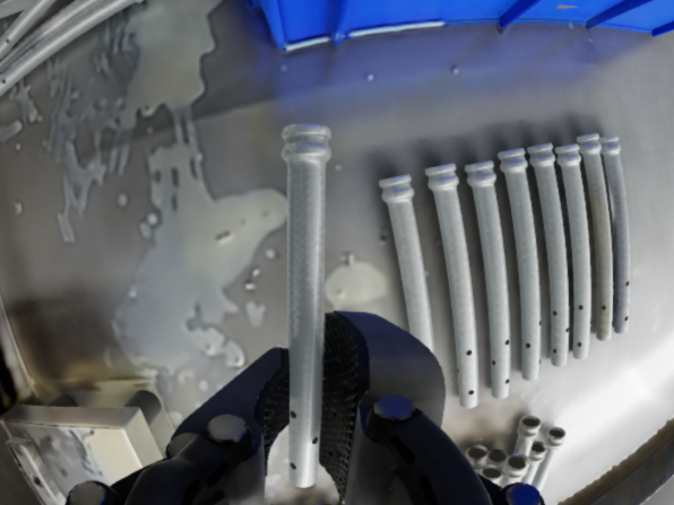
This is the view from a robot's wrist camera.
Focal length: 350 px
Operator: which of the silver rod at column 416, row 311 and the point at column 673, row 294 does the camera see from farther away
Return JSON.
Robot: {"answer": "point at column 673, row 294"}
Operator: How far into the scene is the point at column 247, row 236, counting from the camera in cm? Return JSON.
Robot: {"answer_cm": 16.0}
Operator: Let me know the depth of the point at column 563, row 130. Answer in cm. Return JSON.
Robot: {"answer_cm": 17.2}
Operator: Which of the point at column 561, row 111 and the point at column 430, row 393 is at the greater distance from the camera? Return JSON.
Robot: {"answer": "point at column 561, row 111"}
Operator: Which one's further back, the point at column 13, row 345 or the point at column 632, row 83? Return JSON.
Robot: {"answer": "point at column 632, row 83"}
